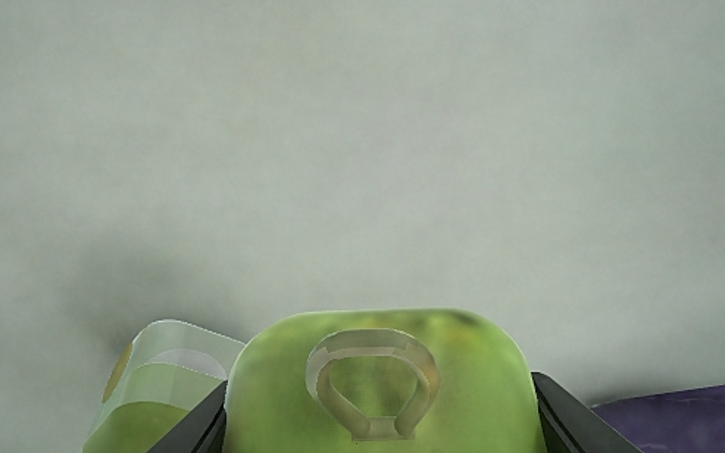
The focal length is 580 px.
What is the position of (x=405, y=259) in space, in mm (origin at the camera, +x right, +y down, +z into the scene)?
(13, 10, 183)

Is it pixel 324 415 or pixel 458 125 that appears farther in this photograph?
pixel 458 125

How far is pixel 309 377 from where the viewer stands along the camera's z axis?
0.06m

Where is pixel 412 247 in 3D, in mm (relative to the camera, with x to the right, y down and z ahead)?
(15, 6, 180)

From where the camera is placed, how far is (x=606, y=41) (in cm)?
13.3

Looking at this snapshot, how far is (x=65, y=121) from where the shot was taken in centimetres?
14.3

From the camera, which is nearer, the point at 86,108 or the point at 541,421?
the point at 541,421

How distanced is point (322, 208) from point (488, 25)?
6.8 cm

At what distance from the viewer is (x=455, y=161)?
156 millimetres

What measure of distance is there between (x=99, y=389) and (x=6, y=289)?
6.1 cm

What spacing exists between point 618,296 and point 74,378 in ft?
0.65

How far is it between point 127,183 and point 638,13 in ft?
0.44

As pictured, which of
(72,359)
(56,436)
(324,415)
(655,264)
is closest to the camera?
(324,415)

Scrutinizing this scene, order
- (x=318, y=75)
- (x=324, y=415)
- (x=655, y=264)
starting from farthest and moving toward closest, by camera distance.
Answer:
(x=655, y=264) → (x=318, y=75) → (x=324, y=415)

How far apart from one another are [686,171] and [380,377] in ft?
0.41

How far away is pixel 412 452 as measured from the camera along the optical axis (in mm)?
73

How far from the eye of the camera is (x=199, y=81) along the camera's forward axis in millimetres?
137

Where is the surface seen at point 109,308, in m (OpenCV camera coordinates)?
(-0.082, 0.026, 0.194)

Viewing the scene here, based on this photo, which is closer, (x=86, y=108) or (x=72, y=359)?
(x=86, y=108)

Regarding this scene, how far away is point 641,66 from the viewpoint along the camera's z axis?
13.8 cm

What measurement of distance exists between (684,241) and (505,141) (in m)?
0.08

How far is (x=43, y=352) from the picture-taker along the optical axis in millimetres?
209

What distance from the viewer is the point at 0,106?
0.457 ft
